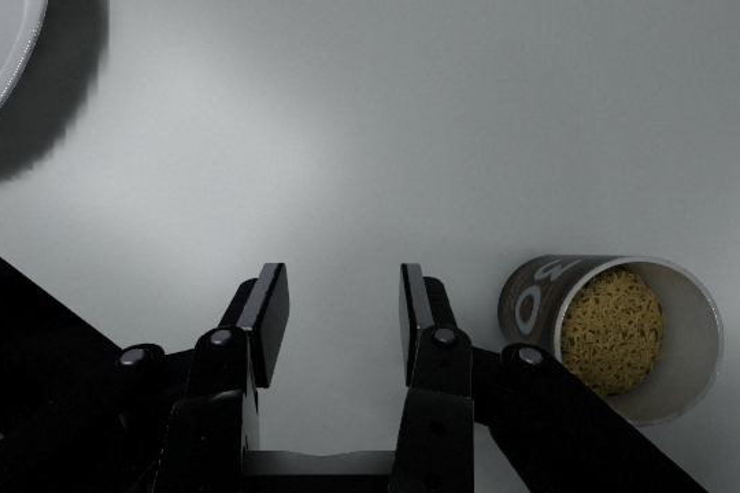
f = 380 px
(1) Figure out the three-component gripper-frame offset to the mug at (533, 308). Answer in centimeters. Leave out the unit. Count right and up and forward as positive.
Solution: +10.8, -6.0, +6.9
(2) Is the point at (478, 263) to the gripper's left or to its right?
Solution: right
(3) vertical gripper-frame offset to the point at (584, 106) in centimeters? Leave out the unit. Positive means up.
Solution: +4.1
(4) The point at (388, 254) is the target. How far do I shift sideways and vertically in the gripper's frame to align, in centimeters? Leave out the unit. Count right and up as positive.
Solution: +2.5, -5.9
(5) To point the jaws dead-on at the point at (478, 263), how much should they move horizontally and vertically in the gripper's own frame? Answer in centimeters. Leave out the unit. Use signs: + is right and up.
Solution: +9.3, -6.5
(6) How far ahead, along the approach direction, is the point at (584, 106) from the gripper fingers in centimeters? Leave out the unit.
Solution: 18.7
